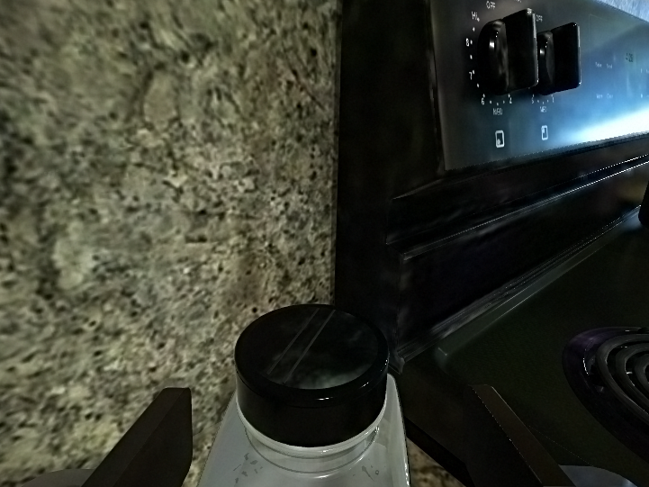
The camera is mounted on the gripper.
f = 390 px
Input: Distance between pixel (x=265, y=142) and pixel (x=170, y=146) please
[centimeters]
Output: approx. 6.4 centimeters
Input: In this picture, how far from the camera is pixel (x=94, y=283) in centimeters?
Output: approx. 22.1 centimeters
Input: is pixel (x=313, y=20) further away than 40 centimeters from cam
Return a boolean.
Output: false
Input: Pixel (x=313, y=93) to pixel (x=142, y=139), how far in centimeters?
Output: approx. 12.3 centimeters
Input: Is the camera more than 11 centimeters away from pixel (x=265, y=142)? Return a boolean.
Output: true
